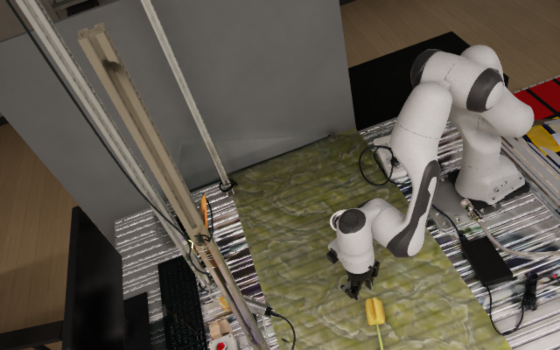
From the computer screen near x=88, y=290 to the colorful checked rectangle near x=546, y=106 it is 6.3 ft.
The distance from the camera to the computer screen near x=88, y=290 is 4.2 ft.
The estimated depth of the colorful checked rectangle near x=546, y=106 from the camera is 6.4 ft.
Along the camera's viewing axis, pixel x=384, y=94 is 7.2 ft out.
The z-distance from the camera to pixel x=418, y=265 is 4.8 ft.
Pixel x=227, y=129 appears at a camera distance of 5.9 ft.
